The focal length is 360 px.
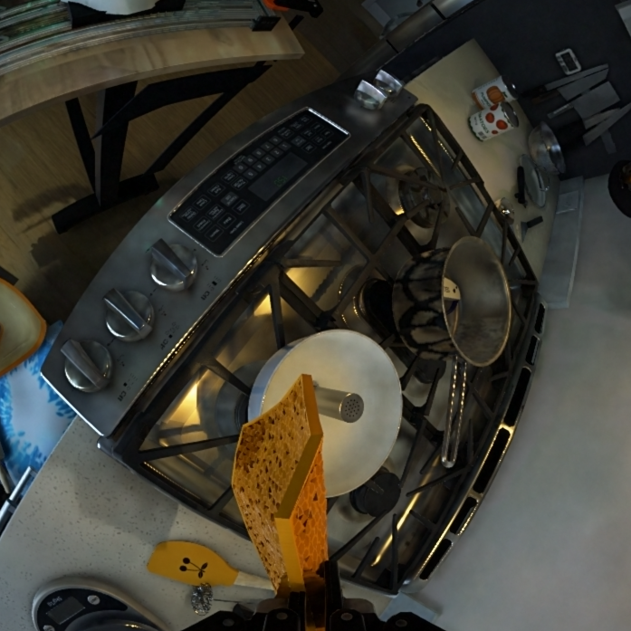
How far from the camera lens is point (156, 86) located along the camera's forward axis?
18.62 inches

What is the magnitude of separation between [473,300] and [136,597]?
2.136 feet

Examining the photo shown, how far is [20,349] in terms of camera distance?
700 mm

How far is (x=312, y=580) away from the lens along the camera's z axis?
0.12m

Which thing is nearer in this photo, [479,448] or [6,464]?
[479,448]

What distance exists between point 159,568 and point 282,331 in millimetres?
336

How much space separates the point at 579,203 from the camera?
3.064 feet

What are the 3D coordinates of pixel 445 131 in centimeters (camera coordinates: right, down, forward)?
(26.1, -37.3, 62.3)

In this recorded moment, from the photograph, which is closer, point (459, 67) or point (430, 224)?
point (430, 224)

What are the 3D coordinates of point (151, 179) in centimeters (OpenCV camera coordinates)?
(-56.6, -47.3, 108.8)

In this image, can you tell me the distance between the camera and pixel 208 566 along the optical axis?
354mm

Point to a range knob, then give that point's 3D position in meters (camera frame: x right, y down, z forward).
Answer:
(126,311), at (-0.181, -0.004, 0.309)

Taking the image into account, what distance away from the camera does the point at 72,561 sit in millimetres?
280

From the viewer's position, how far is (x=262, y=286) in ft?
1.29

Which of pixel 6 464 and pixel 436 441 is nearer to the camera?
pixel 436 441

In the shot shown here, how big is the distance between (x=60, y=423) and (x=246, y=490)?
31.36 inches

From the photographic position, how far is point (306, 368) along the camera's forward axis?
411 millimetres

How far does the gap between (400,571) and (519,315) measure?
0.57m
